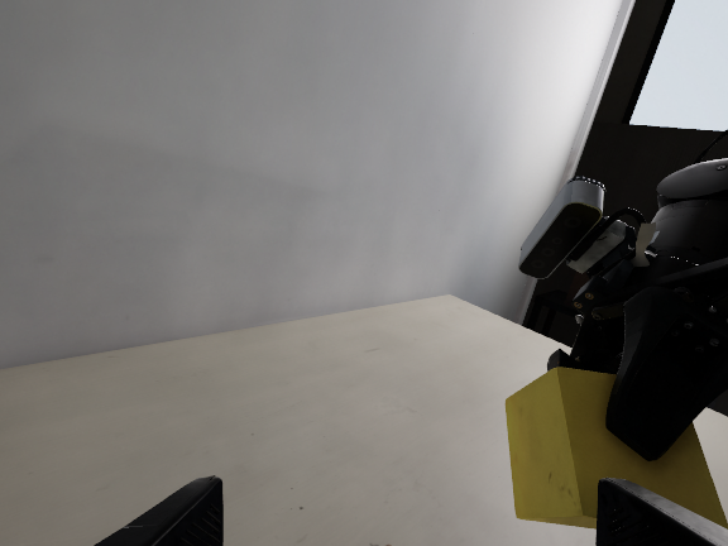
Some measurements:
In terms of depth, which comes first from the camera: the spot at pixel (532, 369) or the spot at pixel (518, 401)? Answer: spot at pixel (518, 401)
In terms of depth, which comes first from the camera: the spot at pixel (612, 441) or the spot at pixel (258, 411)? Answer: spot at pixel (612, 441)
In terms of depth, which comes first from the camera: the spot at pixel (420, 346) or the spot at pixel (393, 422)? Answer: spot at pixel (393, 422)
